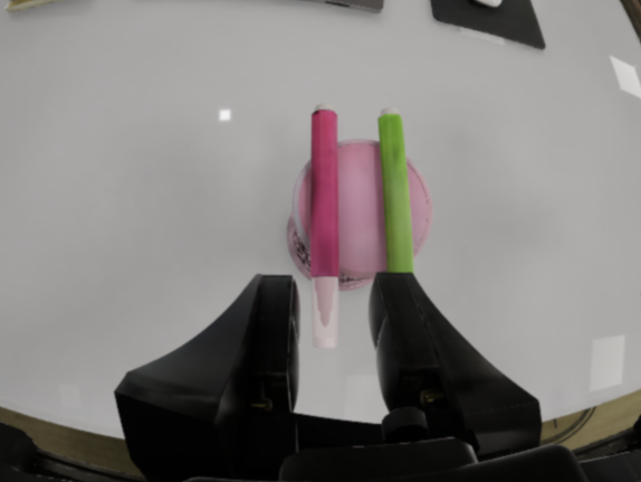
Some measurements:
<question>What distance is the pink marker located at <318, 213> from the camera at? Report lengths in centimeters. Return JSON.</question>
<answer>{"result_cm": 18.1}</answer>
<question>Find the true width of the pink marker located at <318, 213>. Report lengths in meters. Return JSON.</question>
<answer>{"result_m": 0.014}</answer>
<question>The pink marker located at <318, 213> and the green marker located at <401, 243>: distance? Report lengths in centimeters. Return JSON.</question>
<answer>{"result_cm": 4.4}</answer>
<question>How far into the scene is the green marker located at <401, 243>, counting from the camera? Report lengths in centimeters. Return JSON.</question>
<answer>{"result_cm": 18.3}</answer>
